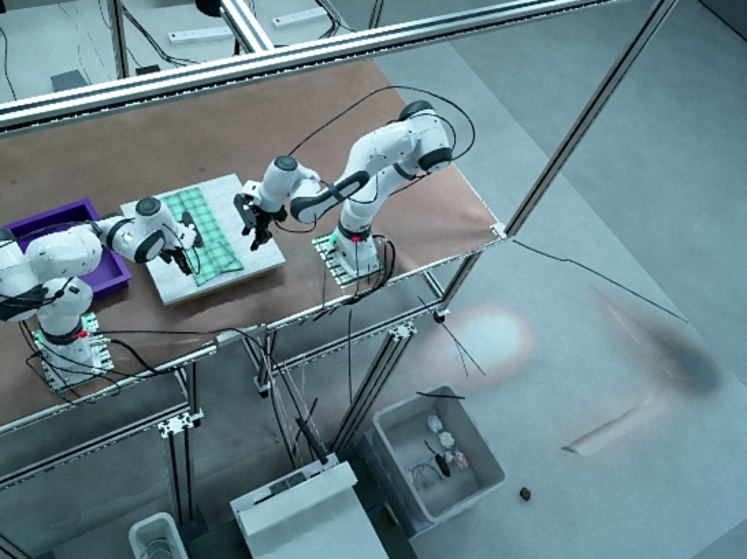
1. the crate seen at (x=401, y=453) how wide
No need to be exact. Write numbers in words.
Forty centimetres
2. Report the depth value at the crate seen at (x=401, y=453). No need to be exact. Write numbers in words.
Two hundred sixty-one centimetres
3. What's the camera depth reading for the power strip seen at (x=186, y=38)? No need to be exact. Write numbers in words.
Two hundred ninety-three centimetres
